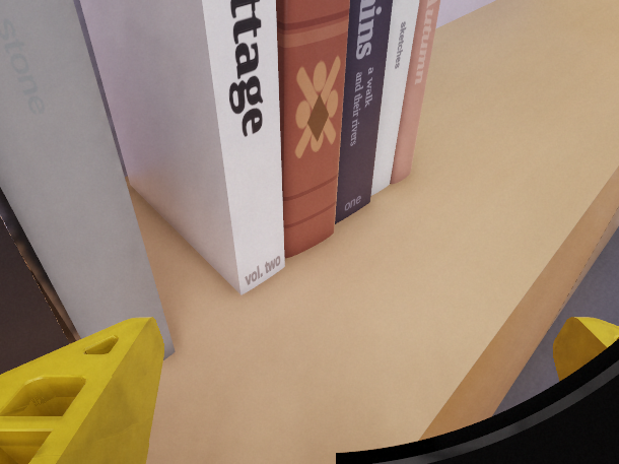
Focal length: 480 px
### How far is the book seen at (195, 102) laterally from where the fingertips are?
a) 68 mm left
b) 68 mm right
a) 68 mm left

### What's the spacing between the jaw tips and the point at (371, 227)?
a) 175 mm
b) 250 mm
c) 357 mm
b) 250 mm

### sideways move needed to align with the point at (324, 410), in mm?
5 mm left

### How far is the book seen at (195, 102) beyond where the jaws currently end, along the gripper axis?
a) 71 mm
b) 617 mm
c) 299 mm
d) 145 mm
d) 145 mm

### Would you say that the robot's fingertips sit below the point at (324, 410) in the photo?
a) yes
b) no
b) no

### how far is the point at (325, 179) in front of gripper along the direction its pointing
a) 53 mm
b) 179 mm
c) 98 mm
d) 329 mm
b) 179 mm

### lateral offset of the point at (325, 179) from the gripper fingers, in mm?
3 mm left

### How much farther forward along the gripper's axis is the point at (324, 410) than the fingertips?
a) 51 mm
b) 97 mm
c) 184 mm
a) 51 mm

